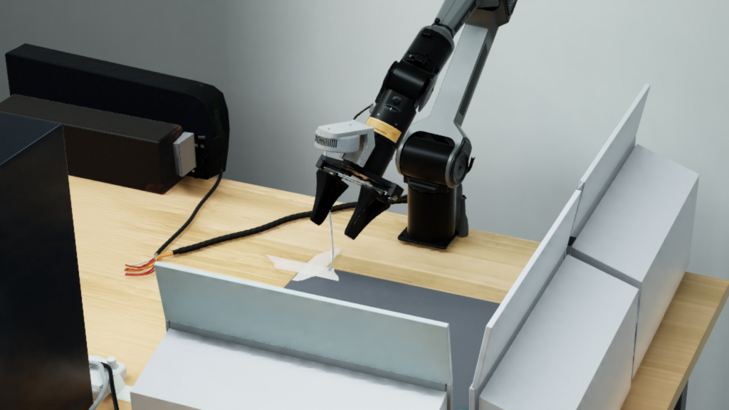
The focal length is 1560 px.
I'm trying to tell which is farther from the camera, point (710, 151) or point (182, 301). Answer: Point (710, 151)
Tell me how far into the scene point (126, 374) sits, measured from the camera. Answer: 2.05 m
Taking depth into account, what's the distance between point (520, 3) and point (182, 301)? Answer: 1.09 m
the depth at point (325, 168)? Answer: 2.21 m
Camera-to-point (702, 244) range? Answer: 2.71 m
